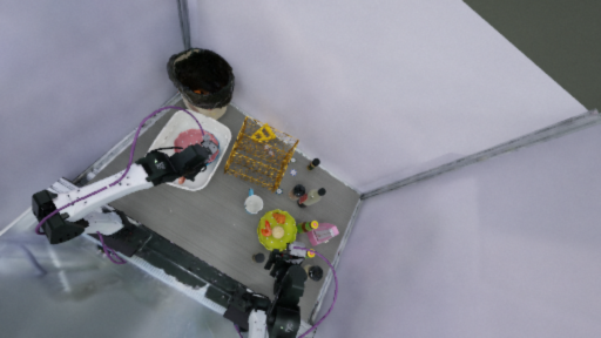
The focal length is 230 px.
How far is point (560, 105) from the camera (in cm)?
57.5
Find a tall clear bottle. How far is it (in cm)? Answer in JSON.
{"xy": [317, 196], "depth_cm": 101.9}
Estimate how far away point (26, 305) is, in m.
0.76
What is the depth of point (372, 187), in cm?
128.0
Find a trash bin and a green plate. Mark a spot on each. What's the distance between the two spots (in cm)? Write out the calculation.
Trash bin: pixel (201, 68), depth ≈ 108.4 cm
Green plate: pixel (271, 240), depth ≈ 108.6 cm
Offset across the image ≈ 88.9 cm
Depth offset = 108.6 - 108.4 = 0.2 cm
Total distance = √(offset across the image² + depth offset²) = √(88.9² + 0.2²) = 88.9 cm
